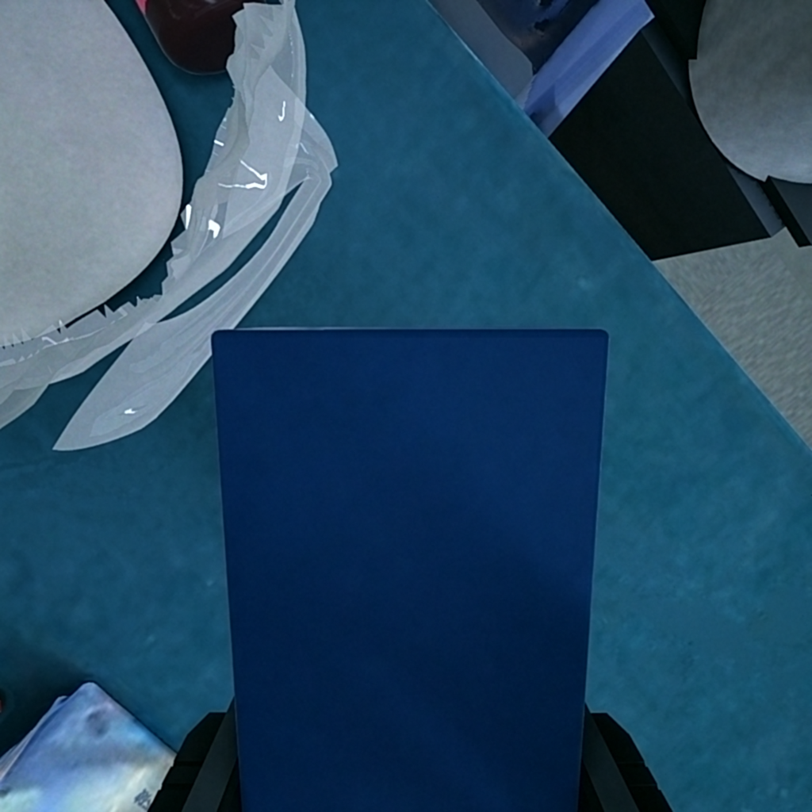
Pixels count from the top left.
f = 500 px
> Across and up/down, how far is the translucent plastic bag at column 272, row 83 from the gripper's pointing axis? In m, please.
It's 0.064 metres left and 0.187 metres up in the gripper's frame.
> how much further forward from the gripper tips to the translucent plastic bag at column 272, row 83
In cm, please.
Close to 17.7 centimetres.
